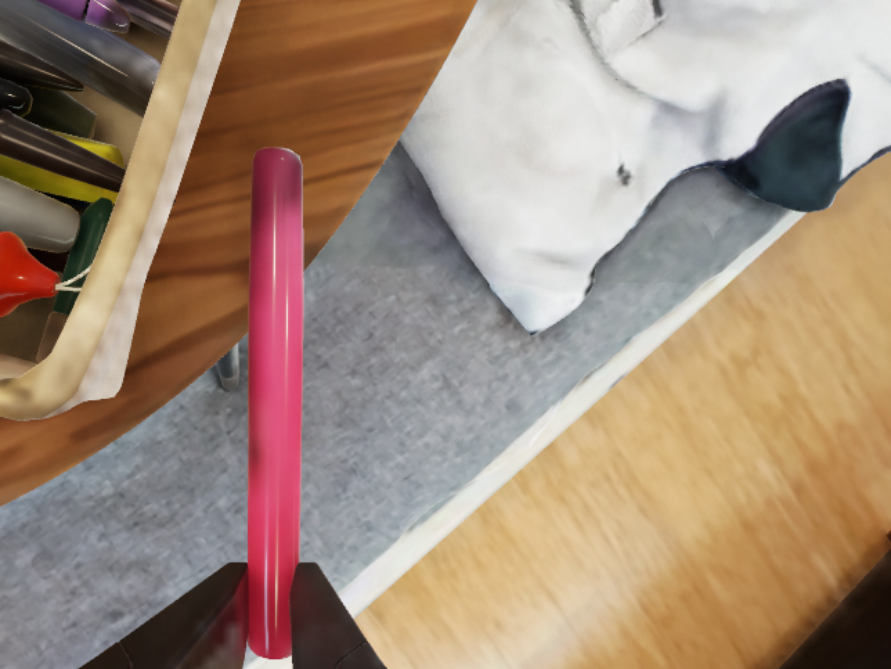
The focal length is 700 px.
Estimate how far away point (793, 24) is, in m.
0.76
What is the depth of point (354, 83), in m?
0.21
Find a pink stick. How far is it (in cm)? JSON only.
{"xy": [281, 213], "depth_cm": 12.7}
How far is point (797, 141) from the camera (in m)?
0.80
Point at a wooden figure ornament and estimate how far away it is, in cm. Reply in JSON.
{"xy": [0, 259], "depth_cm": 13.1}
